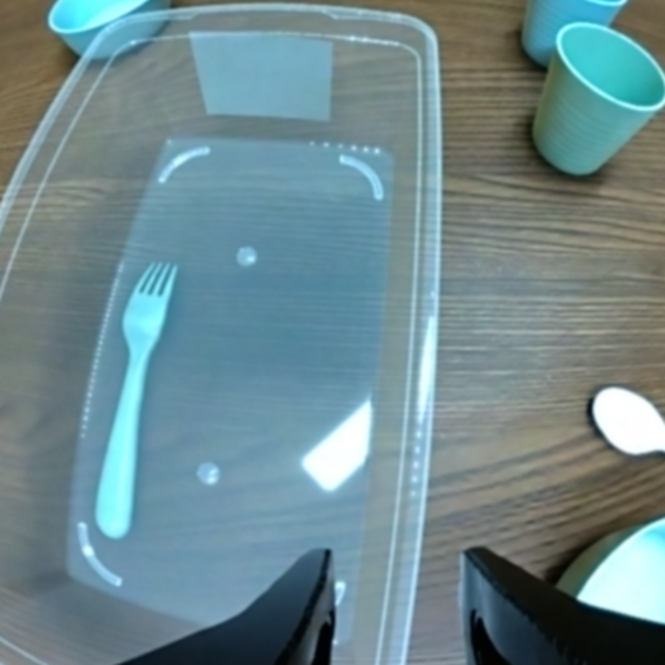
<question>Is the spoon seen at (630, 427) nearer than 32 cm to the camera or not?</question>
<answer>yes</answer>
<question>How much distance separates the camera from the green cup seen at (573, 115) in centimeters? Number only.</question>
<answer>20.8</answer>
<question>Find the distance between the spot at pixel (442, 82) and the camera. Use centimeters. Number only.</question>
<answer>28.7</answer>
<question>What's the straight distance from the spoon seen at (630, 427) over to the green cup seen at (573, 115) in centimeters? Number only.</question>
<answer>18.3</answer>
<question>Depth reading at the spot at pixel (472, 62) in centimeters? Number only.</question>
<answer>29.3</answer>
